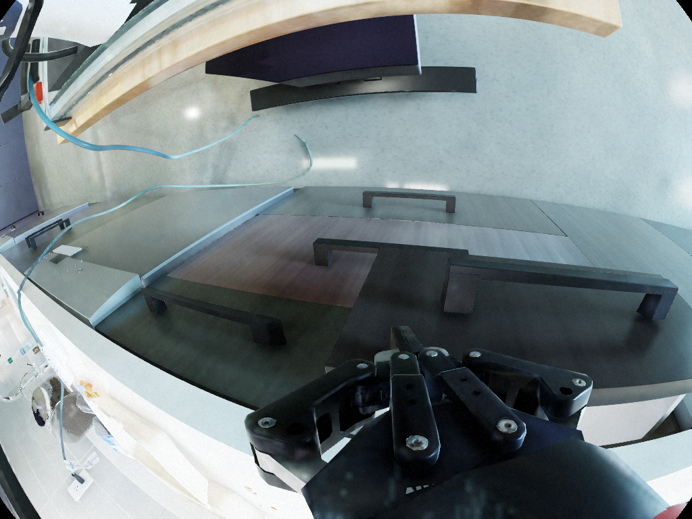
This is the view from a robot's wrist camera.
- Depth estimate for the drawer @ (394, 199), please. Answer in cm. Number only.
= 75.8
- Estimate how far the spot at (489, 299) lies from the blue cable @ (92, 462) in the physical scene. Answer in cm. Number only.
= 110.7
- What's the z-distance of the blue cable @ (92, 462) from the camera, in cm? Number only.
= 48.1
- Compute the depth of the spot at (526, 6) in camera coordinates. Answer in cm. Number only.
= 9.9
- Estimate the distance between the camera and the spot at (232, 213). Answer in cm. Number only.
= 66.4
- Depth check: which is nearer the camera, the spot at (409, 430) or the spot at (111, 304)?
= spot at (409, 430)
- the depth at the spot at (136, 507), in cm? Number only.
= 44.4
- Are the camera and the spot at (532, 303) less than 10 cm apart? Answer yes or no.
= No
